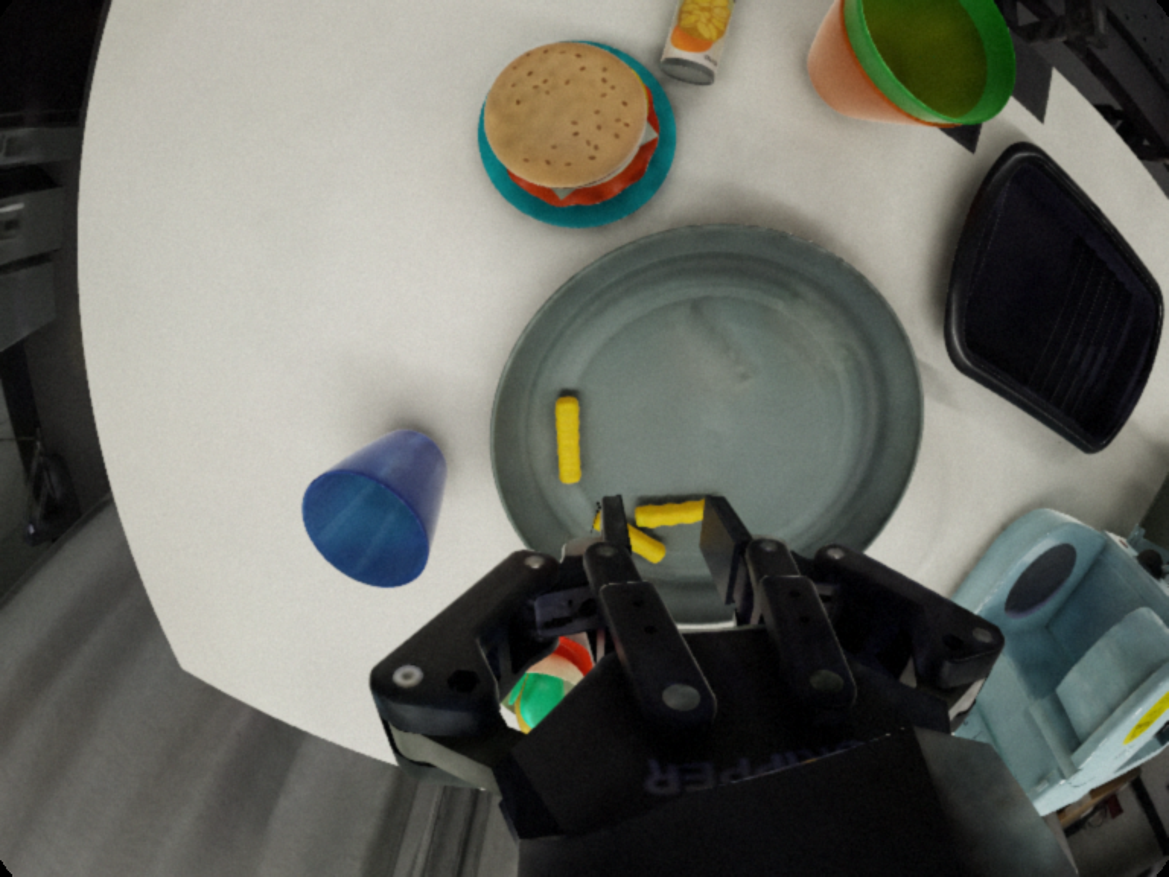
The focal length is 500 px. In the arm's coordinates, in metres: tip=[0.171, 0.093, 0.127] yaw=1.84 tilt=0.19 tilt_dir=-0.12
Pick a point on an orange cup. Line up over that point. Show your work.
Orange cup: at (839, 84)
Spot straight below the gripper: (647, 396)
Offset right in the picture ~ 0.079 m
Offset up in the picture ~ 0.172 m
Picture right, in the arm's axes = (cos(yaw), sin(yaw)) = (cos(1.84), sin(1.84)) = (-0.266, 0.964)
Picture up, in the arm's axes = (-sin(yaw), cos(yaw)) = (-0.964, -0.266)
Move = offset right * picture right + offset up * picture up = 0.079 * (-0.266, 0.964) + 0.172 * (-0.964, -0.266) = (-0.187, 0.030) m
New position = tip + move = (0.171, 0.093) + (-0.187, 0.030) = (-0.016, 0.123) m
Length of the move = sqrt((-0.187)**2 + 0.030**2) = 0.189 m
Lined up already (within 0.02 m)? 0.189 >= 0.02, so no
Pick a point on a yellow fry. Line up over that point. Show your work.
Yellow fry: at (570, 465)
Spot straight below the gripper: (647, 396)
Offset right in the picture ~ -0.043 m
Offset up in the picture ~ -0.039 m
Picture right, in the arm's axes = (cos(yaw), sin(yaw)) = (cos(1.84), sin(1.84)) = (-0.266, 0.964)
Picture up, in the arm's axes = (-sin(yaw), cos(yaw)) = (-0.964, -0.266)
Move = offset right * picture right + offset up * picture up = -0.043 * (-0.266, 0.964) + (-0.039) * (-0.964, -0.266) = (0.049, -0.031) m
New position = tip + move = (0.171, 0.093) + (0.049, -0.031) = (0.220, 0.062) m
Length of the move = sqrt(0.049**2 + (-0.031)**2) = 0.058 m
Lined up already (within 0.02 m)? 0.058 >= 0.02, so no
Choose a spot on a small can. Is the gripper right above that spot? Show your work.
Small can: at (696, 22)
Spot straight below the gripper: (647, 396)
Offset right in the picture ~ 0.015 m
Offset up in the picture ~ 0.200 m
Picture right, in the arm's axes = (cos(yaw), sin(yaw)) = (cos(1.84), sin(1.84)) = (-0.266, 0.964)
Picture up, in the arm's axes = (-sin(yaw), cos(yaw)) = (-0.964, -0.266)
Move = offset right * picture right + offset up * picture up = 0.015 * (-0.266, 0.964) + 0.200 * (-0.964, -0.266) = (-0.197, -0.039) m
New position = tip + move = (0.171, 0.093) + (-0.197, -0.039) = (-0.026, 0.054) m
Length of the move = sqrt((-0.197)**2 + (-0.039)**2) = 0.201 m
Lined up (within 0.02 m)? 0.201 >= 0.02, so no
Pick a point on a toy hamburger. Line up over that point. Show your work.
Toy hamburger: at (563, 149)
Spot straight below the gripper: (647, 396)
Offset right in the picture ~ -0.041 m
Offset up in the picture ~ 0.126 m
Picture right, in the arm's axes = (cos(yaw), sin(yaw)) = (cos(1.84), sin(1.84)) = (-0.266, 0.964)
Picture up, in the arm's axes = (-sin(yaw), cos(yaw)) = (-0.964, -0.266)
Move = offset right * picture right + offset up * picture up = -0.041 * (-0.266, 0.964) + 0.126 * (-0.964, -0.266) = (-0.111, -0.073) m
New position = tip + move = (0.171, 0.093) + (-0.111, -0.073) = (0.060, 0.020) m
Length of the move = sqrt((-0.111)**2 + (-0.073)**2) = 0.133 m
Lined up already (within 0.02 m)? 0.133 >= 0.02, so no
